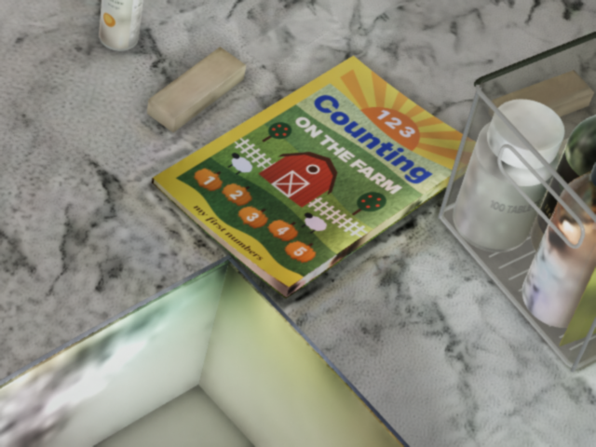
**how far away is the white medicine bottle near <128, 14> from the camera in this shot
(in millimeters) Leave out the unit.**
1182

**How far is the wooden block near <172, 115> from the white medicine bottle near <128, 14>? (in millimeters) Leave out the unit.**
81

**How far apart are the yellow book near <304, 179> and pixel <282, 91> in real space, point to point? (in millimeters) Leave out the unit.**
91

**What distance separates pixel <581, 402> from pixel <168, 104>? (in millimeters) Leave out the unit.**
340

